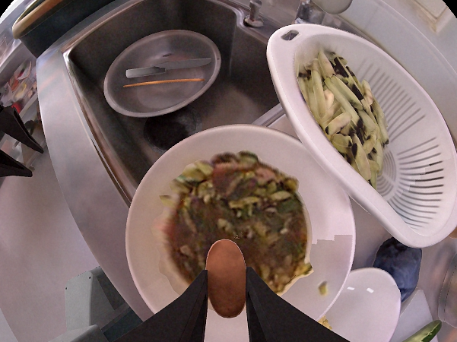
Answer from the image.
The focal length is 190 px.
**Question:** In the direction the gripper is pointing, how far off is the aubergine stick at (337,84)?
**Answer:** about 90 millimetres

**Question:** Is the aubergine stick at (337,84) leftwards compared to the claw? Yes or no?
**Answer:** no

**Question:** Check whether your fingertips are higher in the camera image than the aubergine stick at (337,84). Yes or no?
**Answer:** no

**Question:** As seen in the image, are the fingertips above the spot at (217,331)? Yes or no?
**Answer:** yes

